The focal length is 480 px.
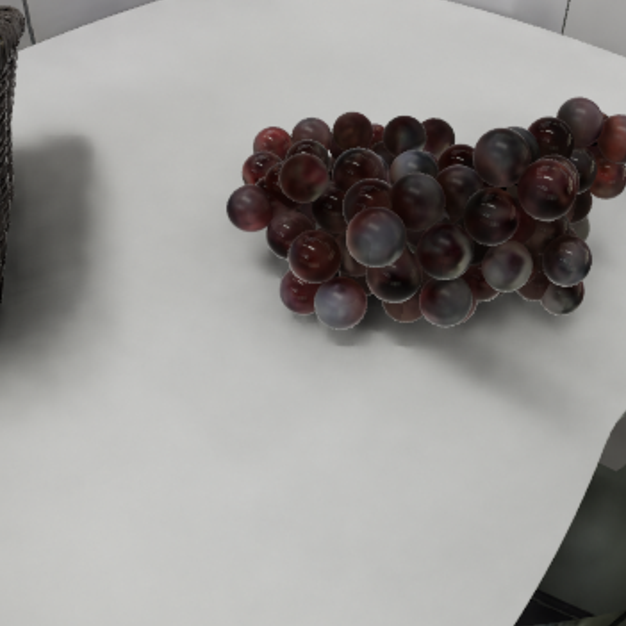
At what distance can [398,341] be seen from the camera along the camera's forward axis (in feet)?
0.60

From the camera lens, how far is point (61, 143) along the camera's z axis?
0.871ft

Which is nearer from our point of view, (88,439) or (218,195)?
(88,439)

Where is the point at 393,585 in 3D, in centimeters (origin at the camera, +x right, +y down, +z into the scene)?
(2.3, 8.4, 12.9)

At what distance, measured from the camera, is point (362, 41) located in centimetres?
36.8

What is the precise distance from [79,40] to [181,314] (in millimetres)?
378

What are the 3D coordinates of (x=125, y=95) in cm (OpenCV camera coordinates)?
(-13.9, -15.2, 30.5)

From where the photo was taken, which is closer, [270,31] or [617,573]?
[270,31]

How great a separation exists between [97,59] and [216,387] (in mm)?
341

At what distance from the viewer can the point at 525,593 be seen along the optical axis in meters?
0.12

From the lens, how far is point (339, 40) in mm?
370

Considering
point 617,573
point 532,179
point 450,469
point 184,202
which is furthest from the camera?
point 617,573

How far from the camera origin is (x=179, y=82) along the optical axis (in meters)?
0.32

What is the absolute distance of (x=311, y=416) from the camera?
0.16 meters

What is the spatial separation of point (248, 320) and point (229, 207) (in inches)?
1.76

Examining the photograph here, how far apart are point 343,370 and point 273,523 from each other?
0.06 m

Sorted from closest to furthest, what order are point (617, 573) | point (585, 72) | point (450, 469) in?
point (450, 469), point (585, 72), point (617, 573)

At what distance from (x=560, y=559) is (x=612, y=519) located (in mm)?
138

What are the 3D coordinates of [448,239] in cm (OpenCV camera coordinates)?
(4.2, -2.2, 14.4)

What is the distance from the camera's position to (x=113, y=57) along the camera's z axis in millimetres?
351

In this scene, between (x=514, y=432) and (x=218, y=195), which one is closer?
(x=514, y=432)

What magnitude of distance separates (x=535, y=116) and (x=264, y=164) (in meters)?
0.22

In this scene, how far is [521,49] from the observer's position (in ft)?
1.22
